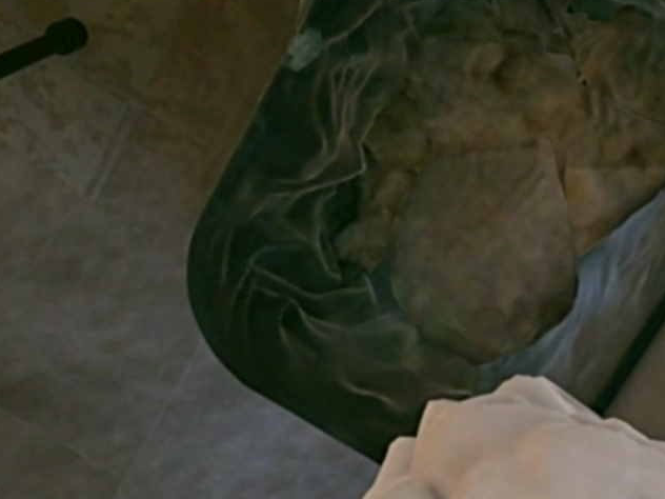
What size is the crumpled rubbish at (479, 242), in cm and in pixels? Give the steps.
True size ≈ 15.1 cm
Edges: (463, 153), (500, 358)
Apparent size = √((500 - 463)² + (358 - 153)²) = 208 px
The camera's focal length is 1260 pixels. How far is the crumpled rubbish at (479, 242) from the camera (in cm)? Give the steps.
Depth = focal length · true size / apparent size = 1260 · 15.1 / 208 = 91.5 cm
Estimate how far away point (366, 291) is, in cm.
93.1
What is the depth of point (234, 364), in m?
0.741
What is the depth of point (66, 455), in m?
1.122
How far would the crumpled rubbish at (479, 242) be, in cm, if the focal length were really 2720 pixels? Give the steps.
Depth = focal length · true size / apparent size = 2720 · 15.1 / 208 = 197.5 cm
